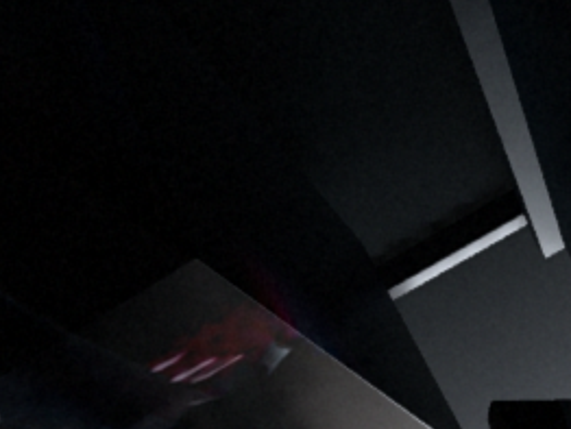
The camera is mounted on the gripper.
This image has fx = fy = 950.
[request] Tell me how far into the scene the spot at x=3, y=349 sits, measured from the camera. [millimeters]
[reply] 242 mm
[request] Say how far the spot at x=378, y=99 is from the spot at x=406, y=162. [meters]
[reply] 0.094 m
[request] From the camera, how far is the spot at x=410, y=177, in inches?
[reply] 28.5 in
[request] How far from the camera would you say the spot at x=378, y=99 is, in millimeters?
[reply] 620 mm
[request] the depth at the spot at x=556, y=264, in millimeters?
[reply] 1012 mm
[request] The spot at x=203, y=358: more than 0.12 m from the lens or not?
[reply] yes
